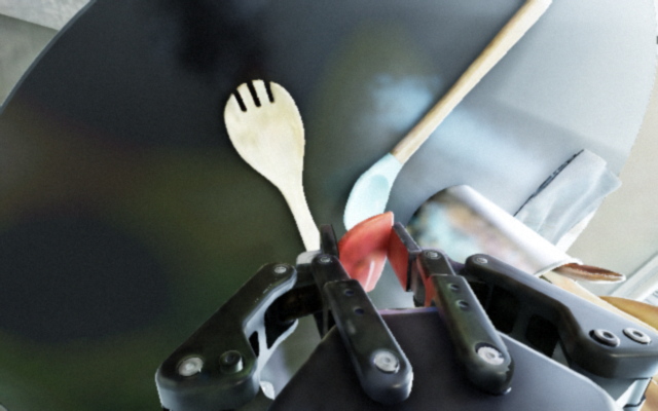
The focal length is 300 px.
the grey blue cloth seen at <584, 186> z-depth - 20.3 inches
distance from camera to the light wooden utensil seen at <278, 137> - 10.7 inches
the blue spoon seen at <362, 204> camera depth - 13.8 inches
